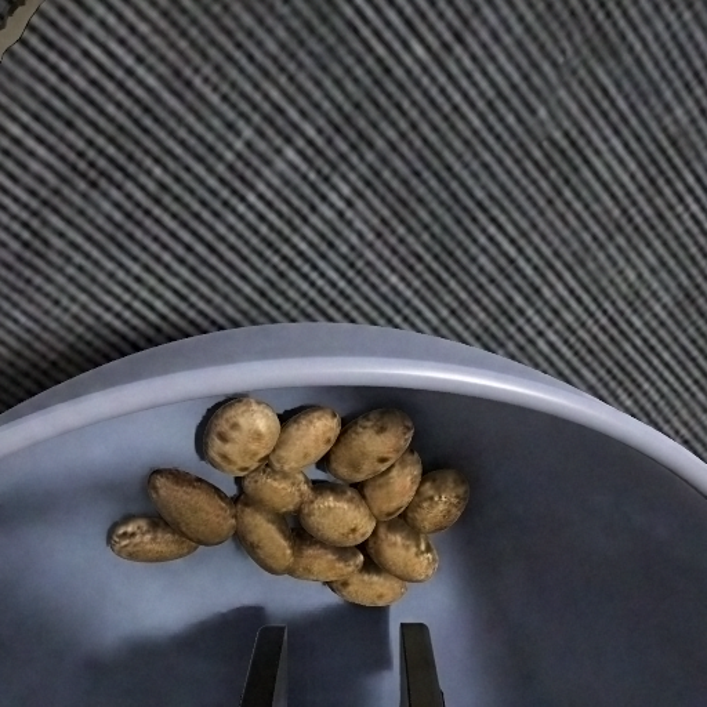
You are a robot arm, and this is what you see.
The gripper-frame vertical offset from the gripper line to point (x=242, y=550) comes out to 1 inch up.
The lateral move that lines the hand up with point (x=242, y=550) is 1 inch left.
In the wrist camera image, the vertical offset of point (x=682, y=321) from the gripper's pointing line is 3 inches up.
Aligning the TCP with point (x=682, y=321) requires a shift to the right.
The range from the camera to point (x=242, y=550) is 6 inches.
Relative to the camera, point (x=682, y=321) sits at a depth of 6 inches.
